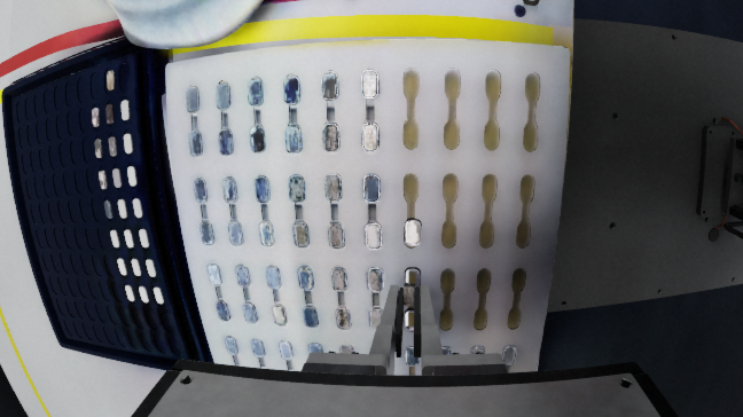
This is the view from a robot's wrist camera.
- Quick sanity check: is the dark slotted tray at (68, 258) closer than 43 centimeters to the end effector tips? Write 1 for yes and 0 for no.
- 1
